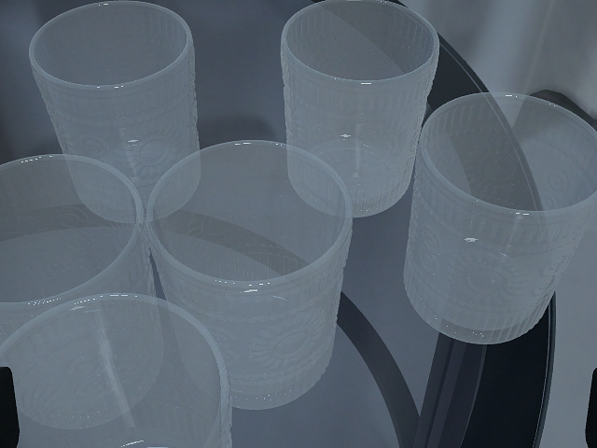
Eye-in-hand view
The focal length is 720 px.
Prompt: Which sits closer to the camera, the clear glass at (492, 251) or the spot at pixel (551, 368), in this frame?
Response: clear glass at (492, 251)

Prompt: Tell me if the spot at pixel (1, 412) is farther away than the spot at pixel (551, 355).
Response: No.

Prompt: Tell me if the spot at pixel (588, 417) is nearer to the camera than 0.05 m.
Response: No.

Prompt: Quick one: depth of the spot at pixel (4, 386)? Use m. Digits only.
Response: 0.119

Prompt: Need depth of the spot at pixel (590, 433) from the camera. Use m. Digits only.
Response: 0.123

Prompt: What's the camera depth reading for the spot at pixel (9, 410)? Use m. Digits only.
Response: 0.121

